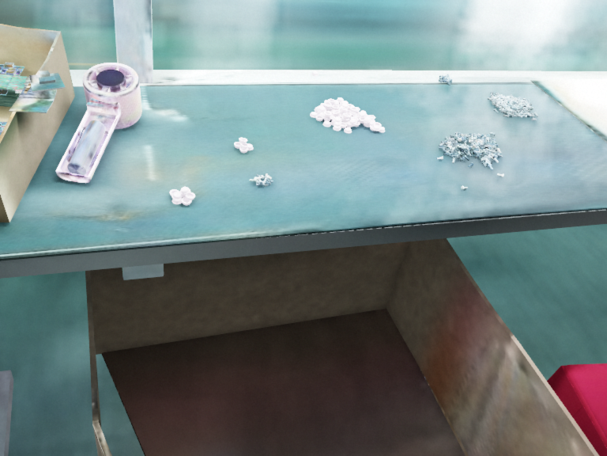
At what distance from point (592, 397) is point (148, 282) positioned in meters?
0.654

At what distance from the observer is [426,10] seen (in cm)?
115.1

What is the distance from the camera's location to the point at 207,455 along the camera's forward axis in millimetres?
850

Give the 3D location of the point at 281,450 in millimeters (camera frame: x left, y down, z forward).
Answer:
(32, 325, 874)

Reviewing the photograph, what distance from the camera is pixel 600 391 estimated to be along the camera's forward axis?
2.757 feet

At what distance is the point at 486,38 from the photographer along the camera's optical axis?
1.088 metres

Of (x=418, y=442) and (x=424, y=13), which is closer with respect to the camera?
(x=418, y=442)

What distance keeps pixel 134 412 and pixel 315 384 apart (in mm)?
284

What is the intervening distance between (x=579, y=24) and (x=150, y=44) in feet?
3.008

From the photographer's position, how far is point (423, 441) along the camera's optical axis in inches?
36.22

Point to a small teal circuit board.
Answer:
[41, 89]

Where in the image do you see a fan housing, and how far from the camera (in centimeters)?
(111, 93), 64.6 centimeters

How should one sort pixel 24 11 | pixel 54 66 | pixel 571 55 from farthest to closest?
pixel 571 55, pixel 24 11, pixel 54 66

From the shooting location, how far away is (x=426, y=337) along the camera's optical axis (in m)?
0.990

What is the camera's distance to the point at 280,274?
0.968 metres

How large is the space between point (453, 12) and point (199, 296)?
2.409 ft

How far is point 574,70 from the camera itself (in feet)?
3.389

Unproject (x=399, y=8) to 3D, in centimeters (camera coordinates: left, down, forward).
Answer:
(-18.3, -41.8, 113.9)

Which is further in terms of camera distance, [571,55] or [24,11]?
[571,55]
